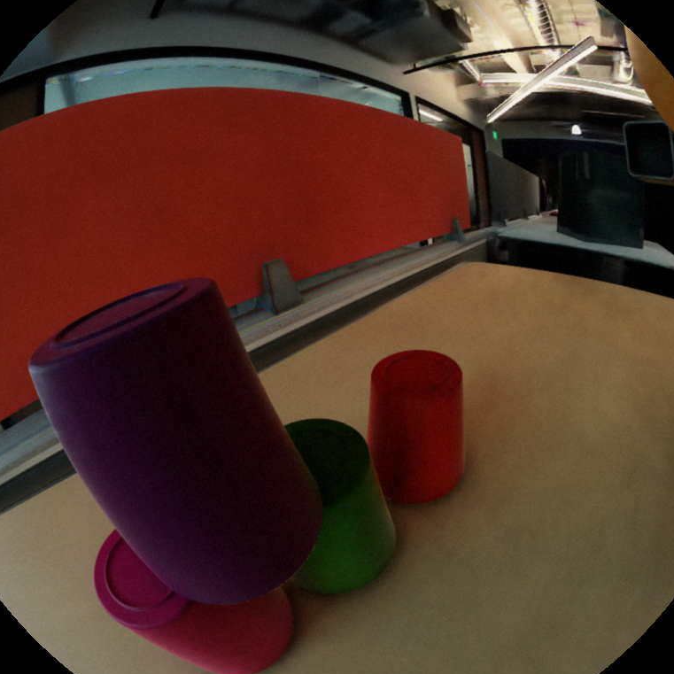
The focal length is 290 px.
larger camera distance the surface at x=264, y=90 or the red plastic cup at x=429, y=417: The surface at x=264, y=90
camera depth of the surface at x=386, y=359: 18.5 cm
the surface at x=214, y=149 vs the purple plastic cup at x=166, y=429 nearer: The purple plastic cup at x=166, y=429
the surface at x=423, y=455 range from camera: 15.5 cm
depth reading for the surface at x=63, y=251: 20.5 cm
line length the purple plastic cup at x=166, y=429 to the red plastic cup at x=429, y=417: 13.2 cm
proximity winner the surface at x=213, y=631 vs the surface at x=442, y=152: The surface at x=213, y=631
